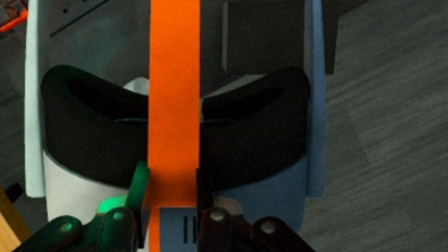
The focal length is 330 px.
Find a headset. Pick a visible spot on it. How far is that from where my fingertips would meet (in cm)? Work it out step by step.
Where the fingertips would meet: pixel (174, 177), depth ≈ 17.4 cm
Headset: pixel (279, 154), depth ≈ 18.0 cm
Ahead = object depth - fingertip depth = 18.0 - 17.4 = 0.6 cm
Right of the fingertips ≈ 5.6 cm
Down from the fingertips ≈ -1.0 cm
Straight-line distance = sqrt(ahead^2 + right^2 + down^2) = sqrt(0.6^2 + 5.6^2 + (-1.0)^2) = 5.7 cm
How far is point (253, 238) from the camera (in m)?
0.12
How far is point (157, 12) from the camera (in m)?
0.17
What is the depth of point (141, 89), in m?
0.39
